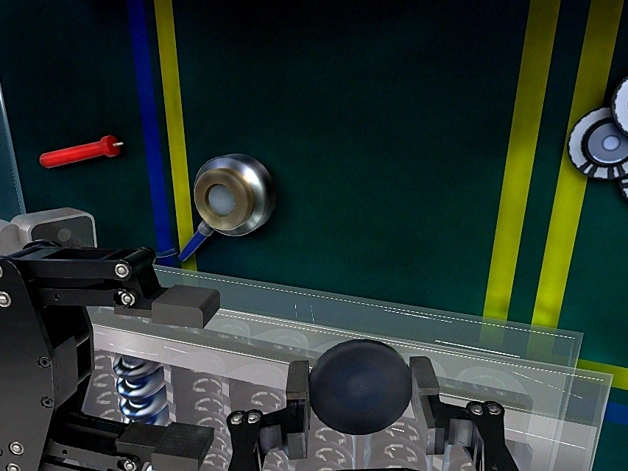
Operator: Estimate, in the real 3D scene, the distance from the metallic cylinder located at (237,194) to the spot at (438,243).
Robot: Approximately 0.14 m.
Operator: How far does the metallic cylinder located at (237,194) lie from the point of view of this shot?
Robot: 0.30 m.
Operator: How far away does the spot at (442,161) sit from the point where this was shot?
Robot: Close to 0.28 m.
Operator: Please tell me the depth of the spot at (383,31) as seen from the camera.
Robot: Approximately 0.27 m.
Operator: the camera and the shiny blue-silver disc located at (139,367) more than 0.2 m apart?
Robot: Yes
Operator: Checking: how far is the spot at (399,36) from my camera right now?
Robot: 0.26 m from the camera.
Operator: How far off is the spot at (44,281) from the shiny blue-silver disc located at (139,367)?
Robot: Looks like 0.19 m.
